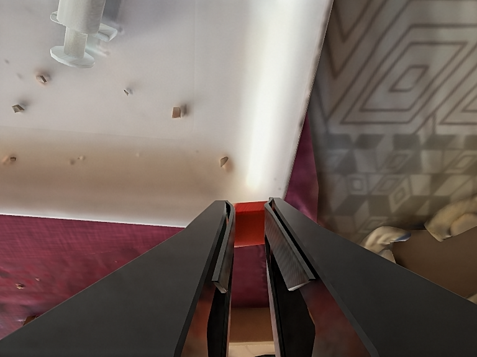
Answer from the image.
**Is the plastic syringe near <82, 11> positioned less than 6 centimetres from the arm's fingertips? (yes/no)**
No

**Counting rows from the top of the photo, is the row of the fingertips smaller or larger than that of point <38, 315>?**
Smaller

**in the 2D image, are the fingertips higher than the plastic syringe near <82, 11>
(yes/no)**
No

